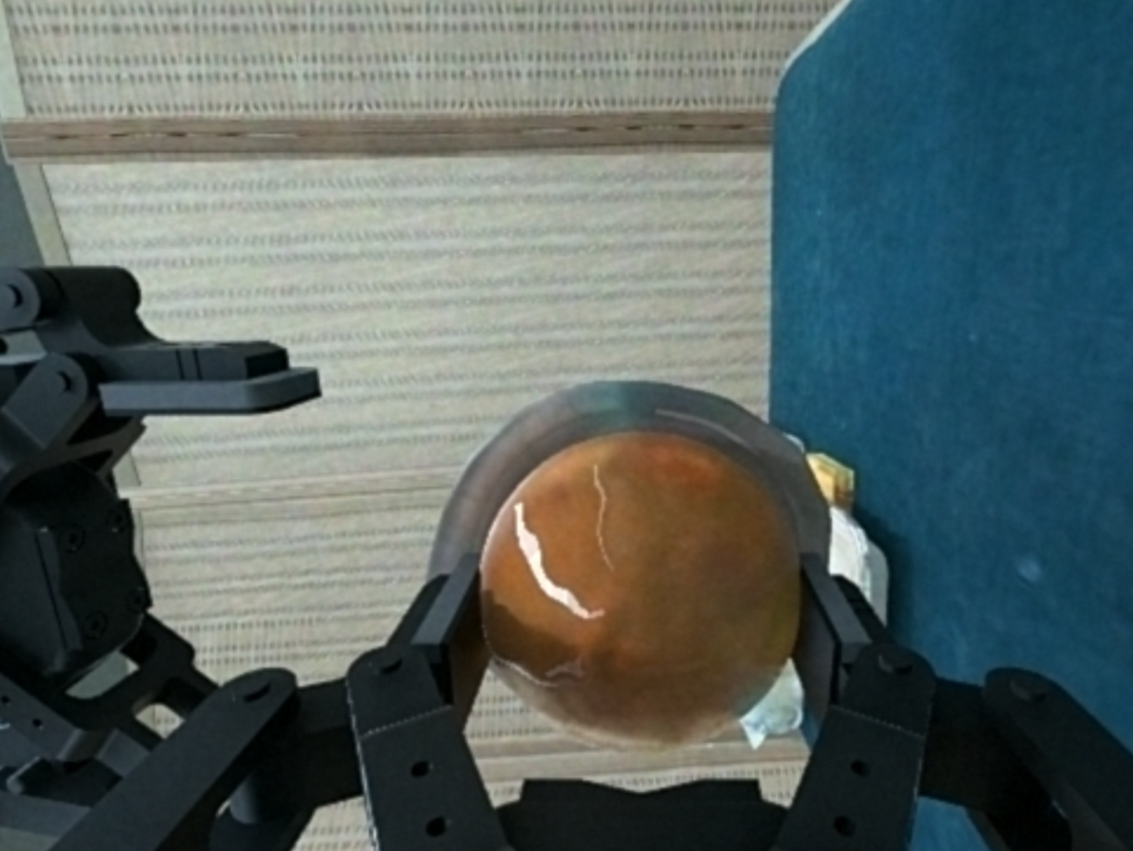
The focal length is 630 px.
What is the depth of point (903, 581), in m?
0.44
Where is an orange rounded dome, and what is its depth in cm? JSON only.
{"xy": [652, 635], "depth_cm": 11.5}
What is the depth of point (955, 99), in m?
0.35
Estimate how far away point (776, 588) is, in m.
0.12
